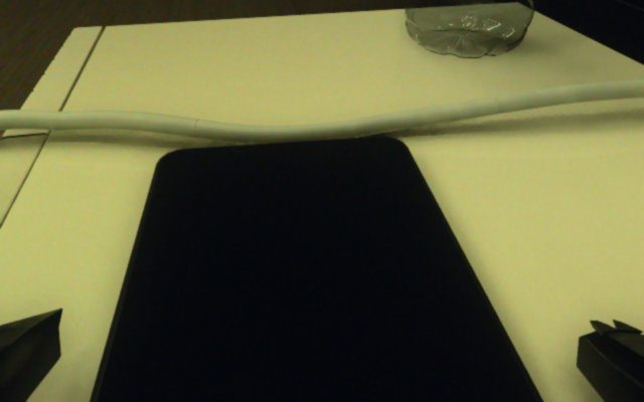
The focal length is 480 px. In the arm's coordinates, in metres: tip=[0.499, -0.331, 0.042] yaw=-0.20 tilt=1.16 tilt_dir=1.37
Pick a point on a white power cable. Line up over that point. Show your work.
White power cable: at (556, 94)
Where the gripper would land: (319, 359)
Error right in the picture: about 0.092 m
Error up in the picture: about 0.115 m
Picture right, in the arm's axes = (cos(yaw), sin(yaw)) = (cos(-0.20), sin(-0.20)) = (0.980, -0.199)
Picture up, in the arm's axes = (-sin(yaw), cos(yaw)) = (0.199, 0.980)
Move = error right * picture right + error up * picture up = 0.092 * (0.980, -0.199) + 0.115 * (0.199, 0.980) = (0.113, 0.094) m
Goal = tip + move = (0.499, -0.331) + (0.113, 0.094) = (0.612, -0.237) m
Distance to move = sqrt(0.113^2 + 0.094^2) = 0.147 m
Lined up already (within 0.02 m)? 0.147 >= 0.02, so no
